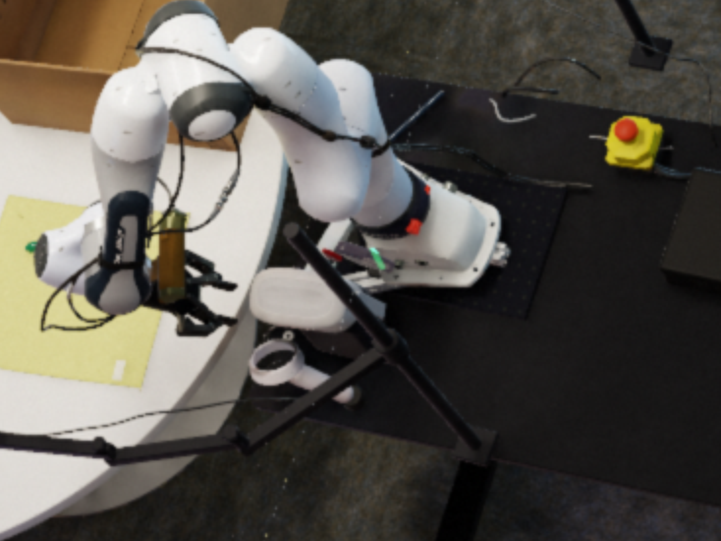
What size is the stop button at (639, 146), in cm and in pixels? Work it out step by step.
Real size ~ 8.9 cm
Endpoints: (607, 138), (661, 152)
Apparent size = sqrt((661 - 607)**2 + (152 - 138)**2) = 56 px
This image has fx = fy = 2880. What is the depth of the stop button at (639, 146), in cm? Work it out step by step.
Depth = focal length * real size / apparent size = 2880 * 8.9 / 56 = 457.7 cm
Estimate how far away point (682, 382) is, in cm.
437.6
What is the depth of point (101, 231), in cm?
431.1
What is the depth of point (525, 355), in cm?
448.8
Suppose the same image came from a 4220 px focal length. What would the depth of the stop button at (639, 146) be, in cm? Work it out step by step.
Depth = focal length * real size / apparent size = 4220 * 8.9 / 56 = 670.7 cm
